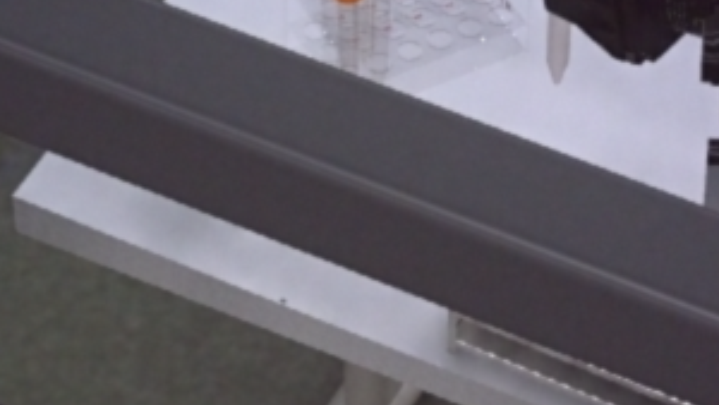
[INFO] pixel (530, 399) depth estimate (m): 2.77
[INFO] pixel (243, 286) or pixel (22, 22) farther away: pixel (243, 286)
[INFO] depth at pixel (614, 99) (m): 2.95
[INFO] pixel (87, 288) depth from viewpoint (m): 3.74
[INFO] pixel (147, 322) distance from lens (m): 3.71
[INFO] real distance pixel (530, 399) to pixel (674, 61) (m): 0.32
